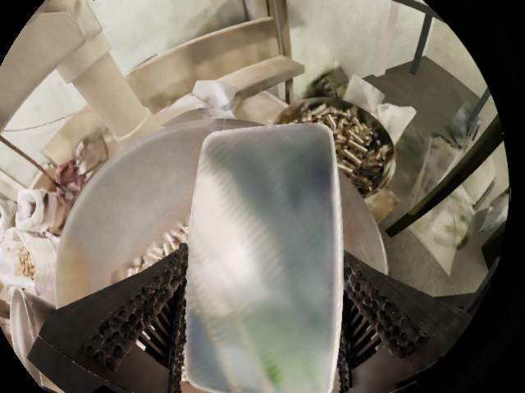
| fingertip offset to the small grey bag @ (221, 92) | left 3.2 inches, then up 3.5 inches, then forward 13.3 inches |
